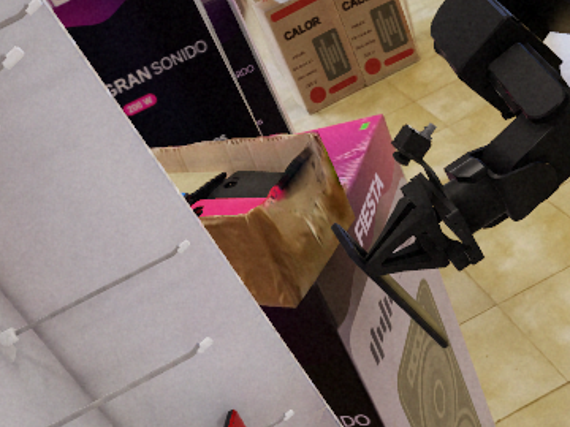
What is the depth value of the black phone case seen at <387, 280> in mm? -> Its depth is about 744 mm.
What is the depth value of the spot at <13, 212> in mm? -> Its depth is about 643 mm.
What is the depth value of the spot at <222, 5> in mm? -> Its depth is about 2364 mm.
What is the depth value of the spot at <18, 92> in mm? -> Its depth is about 605 mm.
What is the depth value of the spot at <243, 114> in mm? -> Its depth is about 1543 mm.
What is the depth value of the spot at <284, 312> in mm? -> Its depth is about 931 mm.
dist the black phone case seen at <387, 280> to the spot at <284, 312> in mm? -> Looks like 221 mm.
